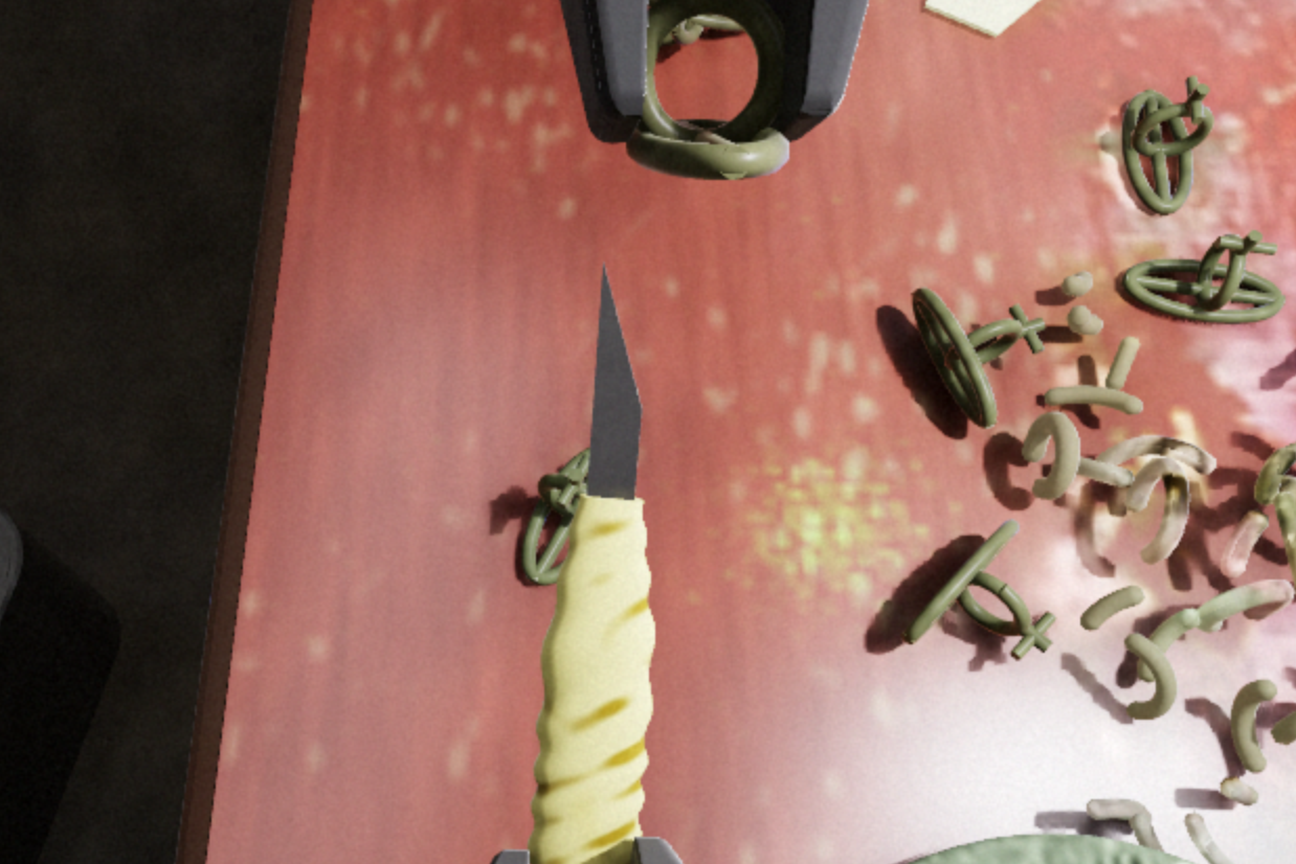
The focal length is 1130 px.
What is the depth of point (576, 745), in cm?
10.5
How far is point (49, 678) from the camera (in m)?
0.817
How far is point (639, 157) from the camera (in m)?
0.097
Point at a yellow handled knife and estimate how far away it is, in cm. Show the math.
Location: (599, 714)
Edge pixels: (540, 711), (650, 719)
Span in the image = √((650 − 540)² + (719 − 711)²) = 110 px
Actual span ≈ 1.0 cm
Depth = focal length × actual span ÷ span in the image = 1130 × 1.0 ÷ 110 = 10.3 cm
